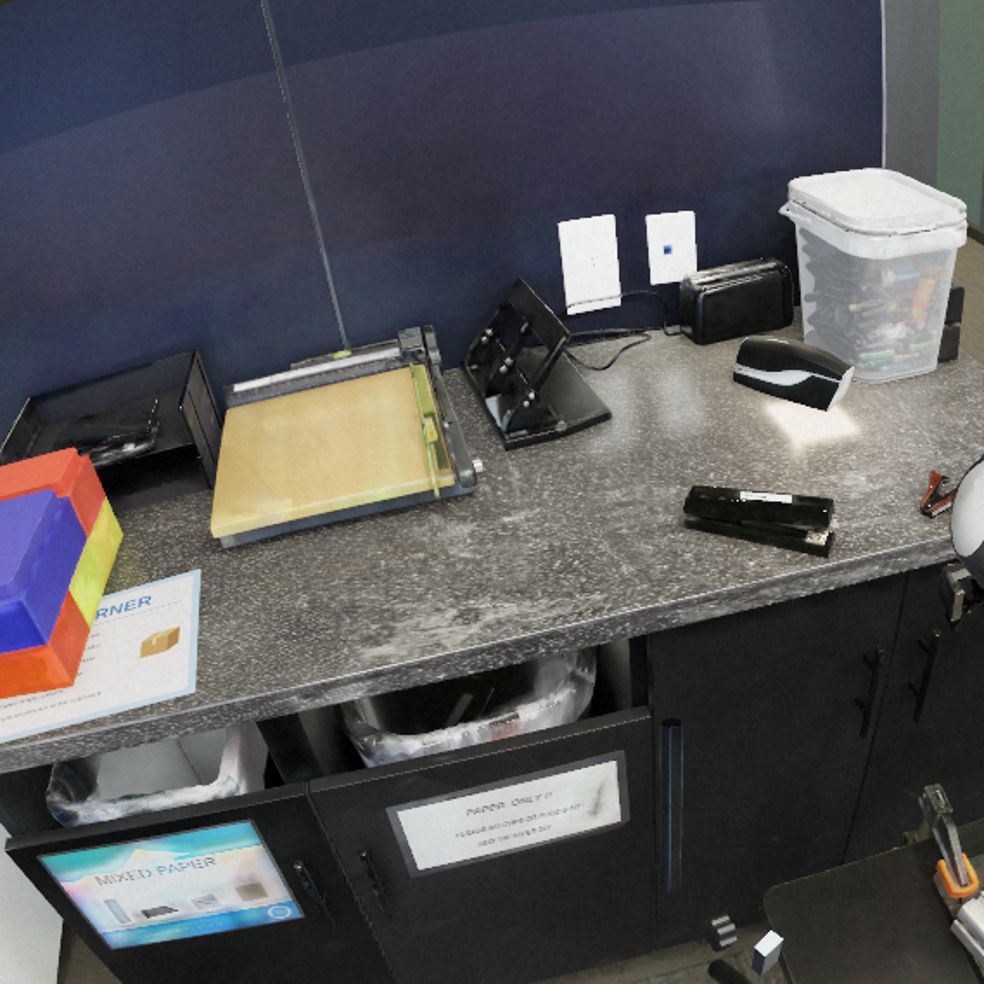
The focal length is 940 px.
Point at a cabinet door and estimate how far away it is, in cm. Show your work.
Position in the image: (568, 825)
Endpoints: (358, 895), (651, 829)
Apparent size = sqrt((651 - 358)^2 + (895 - 829)^2) = 300 px
Physical size: about 39.8 cm
Depth = focal length * physical size / apparent size = 940 * 39.8 / 300 = 124.7 cm
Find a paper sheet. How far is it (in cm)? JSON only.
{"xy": [146, 632], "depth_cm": 102.1}
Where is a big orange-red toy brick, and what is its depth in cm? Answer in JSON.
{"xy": [31, 673], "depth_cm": 95.0}
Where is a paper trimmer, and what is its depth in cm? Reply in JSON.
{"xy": [345, 466], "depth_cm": 112.3}
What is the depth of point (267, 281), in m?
1.256
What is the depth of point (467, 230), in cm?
125.8
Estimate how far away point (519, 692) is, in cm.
153.5
